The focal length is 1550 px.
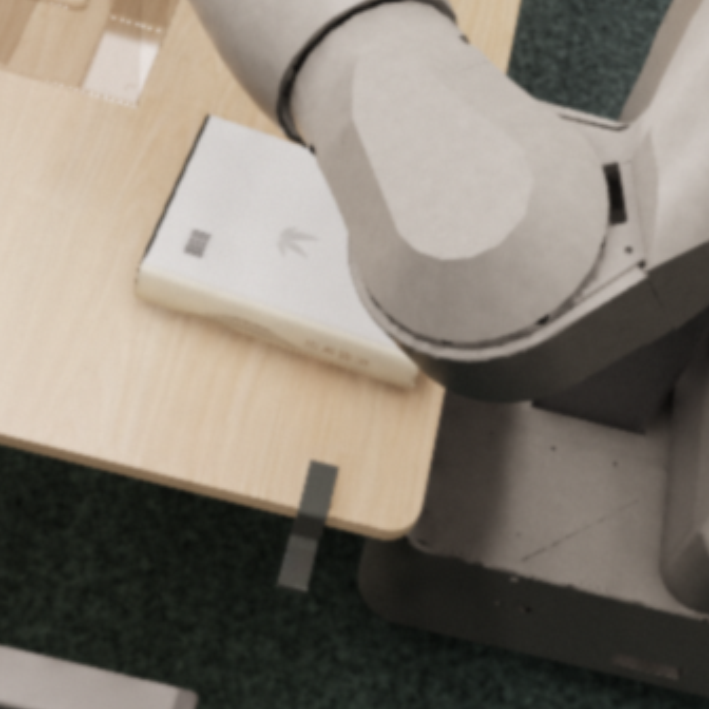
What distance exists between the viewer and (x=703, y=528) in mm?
1421

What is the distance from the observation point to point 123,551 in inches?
67.46

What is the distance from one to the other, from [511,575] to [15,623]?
535mm

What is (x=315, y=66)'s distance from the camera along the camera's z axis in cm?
67.1

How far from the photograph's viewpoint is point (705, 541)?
4.655 feet

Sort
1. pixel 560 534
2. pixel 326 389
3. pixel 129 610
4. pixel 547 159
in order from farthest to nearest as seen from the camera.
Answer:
pixel 129 610, pixel 560 534, pixel 326 389, pixel 547 159

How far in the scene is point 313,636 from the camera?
169.9cm

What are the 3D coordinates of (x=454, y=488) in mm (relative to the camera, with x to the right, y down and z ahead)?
(99, 132, 1529)

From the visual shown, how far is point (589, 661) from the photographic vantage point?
5.376 ft

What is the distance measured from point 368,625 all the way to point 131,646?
0.842 ft

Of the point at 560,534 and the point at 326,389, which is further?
the point at 560,534

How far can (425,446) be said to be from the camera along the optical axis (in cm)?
110.7

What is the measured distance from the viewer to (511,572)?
1.495m

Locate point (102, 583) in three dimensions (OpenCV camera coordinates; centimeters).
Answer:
(-27.1, 24.7, 169.1)

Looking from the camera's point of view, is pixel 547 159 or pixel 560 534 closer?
pixel 547 159

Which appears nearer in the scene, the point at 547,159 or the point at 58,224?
the point at 547,159

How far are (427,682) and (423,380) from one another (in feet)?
2.147

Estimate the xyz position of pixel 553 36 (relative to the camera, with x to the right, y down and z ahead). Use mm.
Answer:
(286, -456, 2214)

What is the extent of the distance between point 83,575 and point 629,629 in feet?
1.925

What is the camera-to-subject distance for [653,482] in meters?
1.570

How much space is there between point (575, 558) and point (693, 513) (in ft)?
0.432

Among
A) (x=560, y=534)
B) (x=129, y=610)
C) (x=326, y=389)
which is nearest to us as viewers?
(x=326, y=389)

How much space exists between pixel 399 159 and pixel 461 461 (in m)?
0.952
